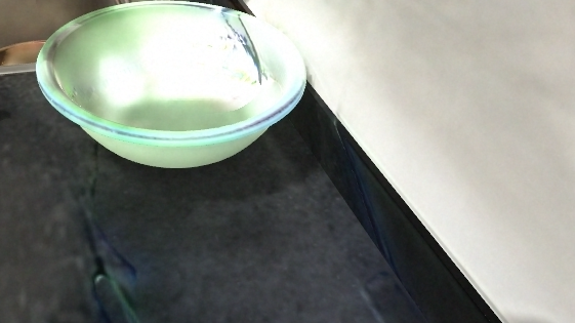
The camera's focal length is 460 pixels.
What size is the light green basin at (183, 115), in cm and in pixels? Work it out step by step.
Real span: about 25.8 cm
Opposite edges: (39, 84), (305, 84)
Span in the image = 305 - 39 = 266 px
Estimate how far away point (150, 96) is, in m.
0.572
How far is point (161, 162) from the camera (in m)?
0.439
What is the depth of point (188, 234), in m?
0.425
